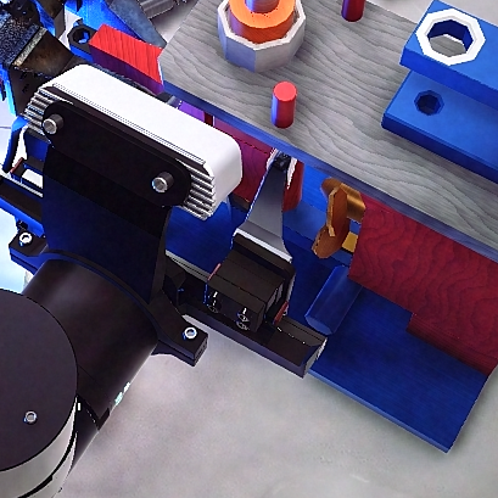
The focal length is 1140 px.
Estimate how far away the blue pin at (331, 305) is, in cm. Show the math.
Physical span ≈ 3.1 cm
Endpoints: (316, 329), (348, 278)
Apparent span = sqrt((348 - 316)^2 + (329 - 278)^2) = 60 px
Depth = focal length * physical span / apparent span = 1140 * 3.1 / 60 = 58.9 cm
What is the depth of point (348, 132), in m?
0.452
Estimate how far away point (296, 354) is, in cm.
44.1
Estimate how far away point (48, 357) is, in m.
0.358
